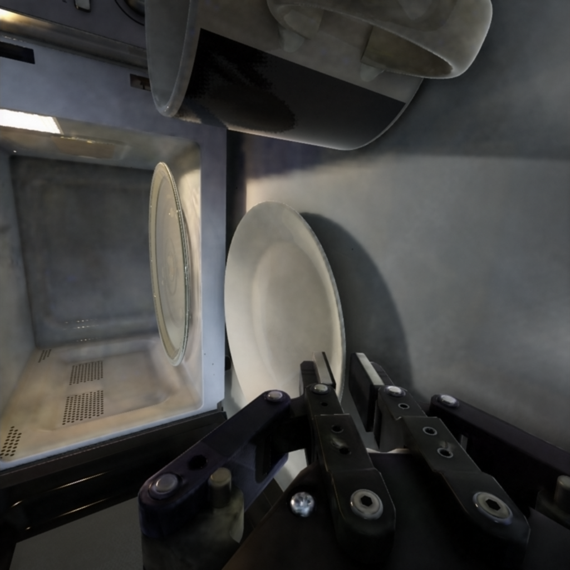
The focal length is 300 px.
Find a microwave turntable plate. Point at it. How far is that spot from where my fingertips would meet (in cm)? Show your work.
Where the fingertips would meet: at (336, 369), depth ~ 16.4 cm
Microwave turntable plate: at (168, 204), depth ~ 39.1 cm
Forward = object depth - fingertip depth = 39.1 - 16.4 = 22.7 cm
Right of the fingertips ~ -17.9 cm
Down from the fingertips ~ -15.0 cm
Straight-line distance = sqrt(forward**2 + right**2 + down**2) = sqrt(22.7**2 + (-17.9)**2 + (-15.0)**2) = 32.6 cm
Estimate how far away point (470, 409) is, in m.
0.11
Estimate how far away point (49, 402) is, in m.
0.35
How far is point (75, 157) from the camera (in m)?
0.41
